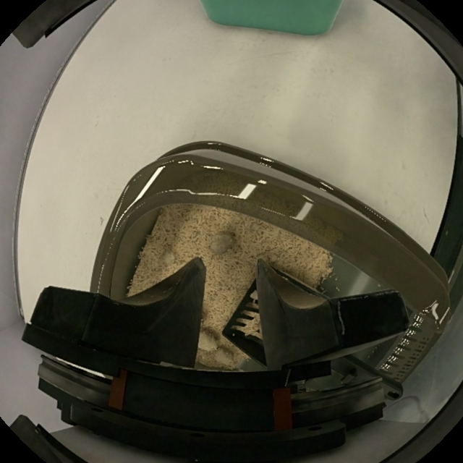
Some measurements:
How far must the jaws travel forward to reach the level of pixel column 341, row 99 in centimeters? Leave out the unit.
=> 14.8
How far forward is pixel column 303, row 51, measured from the fingertips along where the gripper points in centimeters? Leave out the unit.
=> 19.9
How big is the sideways gap from the hand to pixel column 197, row 5, and which way in centimeters? Leave out the unit. Count right as positive.
=> -5.1
how much to nudge the hand left or right for pixel column 303, row 51
Measure in centimeters. Leave out the unit. Use signs: + is right.
=> 9.1
Right or left: which way to slide the gripper toward pixel column 341, row 99?
=> right
how far do I still have to push forward to be even with pixel column 197, row 5
Measure in centimeters. Leave out the unit.
=> 30.3
